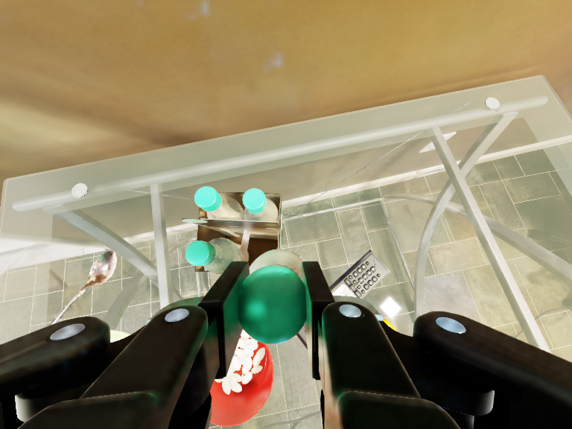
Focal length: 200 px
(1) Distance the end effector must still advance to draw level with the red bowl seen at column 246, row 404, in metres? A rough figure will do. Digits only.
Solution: 0.18
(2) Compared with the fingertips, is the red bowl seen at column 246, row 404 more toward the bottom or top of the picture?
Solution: Bottom.
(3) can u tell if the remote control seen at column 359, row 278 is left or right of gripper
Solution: right
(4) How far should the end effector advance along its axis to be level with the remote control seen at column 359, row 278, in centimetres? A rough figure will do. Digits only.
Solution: 24
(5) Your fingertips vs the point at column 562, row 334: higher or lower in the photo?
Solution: Higher.
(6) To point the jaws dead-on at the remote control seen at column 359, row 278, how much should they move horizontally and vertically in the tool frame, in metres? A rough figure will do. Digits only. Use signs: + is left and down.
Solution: -0.13, 0.10
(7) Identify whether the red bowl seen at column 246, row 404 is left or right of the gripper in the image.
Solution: left
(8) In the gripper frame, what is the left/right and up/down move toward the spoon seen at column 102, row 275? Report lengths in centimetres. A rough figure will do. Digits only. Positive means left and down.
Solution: 33, 10
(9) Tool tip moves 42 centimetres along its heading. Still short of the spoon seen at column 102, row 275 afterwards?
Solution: No.
